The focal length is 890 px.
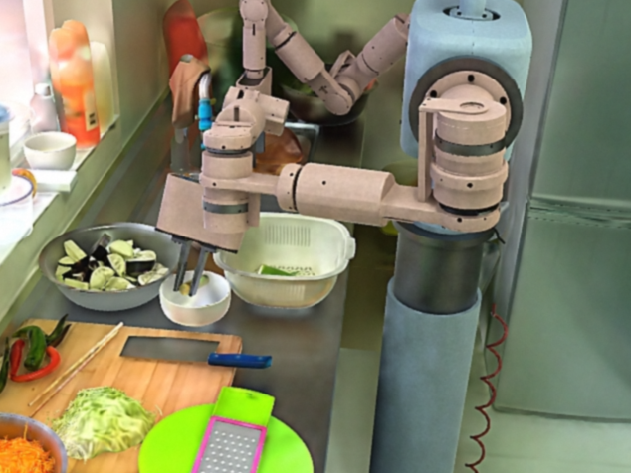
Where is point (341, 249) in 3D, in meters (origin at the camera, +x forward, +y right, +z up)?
(1.716, 0.051, -0.026)

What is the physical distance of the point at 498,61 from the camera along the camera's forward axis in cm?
129.3

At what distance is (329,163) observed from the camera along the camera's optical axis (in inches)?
91.01

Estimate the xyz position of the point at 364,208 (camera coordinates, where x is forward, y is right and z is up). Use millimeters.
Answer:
(1166, 65, 37)

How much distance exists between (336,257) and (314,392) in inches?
14.34

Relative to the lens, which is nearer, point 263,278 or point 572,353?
point 263,278

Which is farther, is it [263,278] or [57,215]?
[57,215]

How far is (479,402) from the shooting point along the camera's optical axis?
2.639 meters

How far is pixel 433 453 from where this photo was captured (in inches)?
68.71

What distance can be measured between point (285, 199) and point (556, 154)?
1185 mm

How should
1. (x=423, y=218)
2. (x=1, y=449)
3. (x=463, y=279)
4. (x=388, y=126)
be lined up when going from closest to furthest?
(x=423, y=218) → (x=1, y=449) → (x=463, y=279) → (x=388, y=126)

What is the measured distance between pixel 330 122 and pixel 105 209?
75.0 cm

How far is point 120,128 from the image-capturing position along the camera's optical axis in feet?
7.222

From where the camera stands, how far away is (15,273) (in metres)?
1.615

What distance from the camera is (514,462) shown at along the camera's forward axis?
7.928ft

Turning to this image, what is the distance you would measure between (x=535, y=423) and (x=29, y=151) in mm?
1590

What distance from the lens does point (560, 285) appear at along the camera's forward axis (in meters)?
2.363
